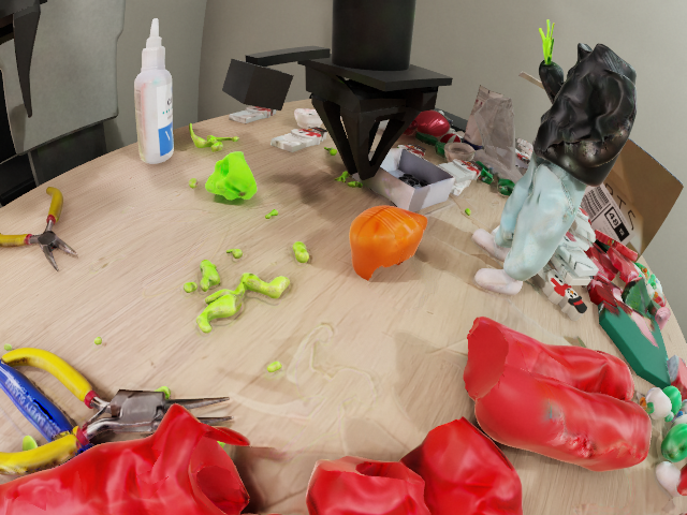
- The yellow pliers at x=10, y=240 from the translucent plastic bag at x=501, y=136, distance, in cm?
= 50.7
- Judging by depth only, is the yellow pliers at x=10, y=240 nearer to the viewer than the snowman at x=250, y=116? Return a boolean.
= True
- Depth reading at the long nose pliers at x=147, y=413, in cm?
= 8.9
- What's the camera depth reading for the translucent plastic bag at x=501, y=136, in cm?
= 32.5
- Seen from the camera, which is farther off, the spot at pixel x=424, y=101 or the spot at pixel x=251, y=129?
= spot at pixel x=251, y=129
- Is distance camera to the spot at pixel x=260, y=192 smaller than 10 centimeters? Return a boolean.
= False
